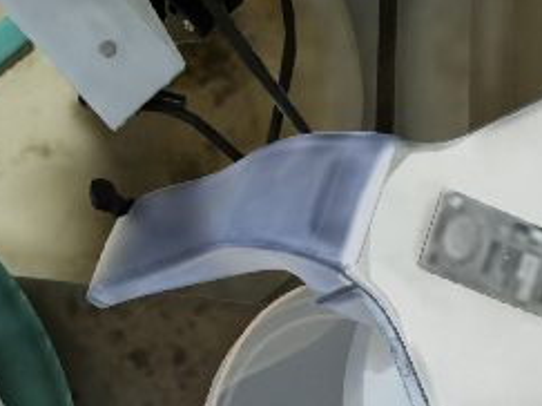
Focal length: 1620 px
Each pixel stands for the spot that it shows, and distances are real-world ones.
Euclidean distance the spot at x=128, y=1 to the spot at x=487, y=155: 24 cm
real distance the teal spoon located at x=7, y=39 to the spot at x=179, y=308: 21 cm
camera range to the teal spoon located at x=7, y=39: 78 cm
deeper of the spot at x=128, y=1 and the spot at x=331, y=137: the spot at x=128, y=1
nearer of the spot at x=32, y=286 and the spot at x=413, y=146: the spot at x=413, y=146
range the spot at x=45, y=43 to the spot at x=413, y=146: 24 cm
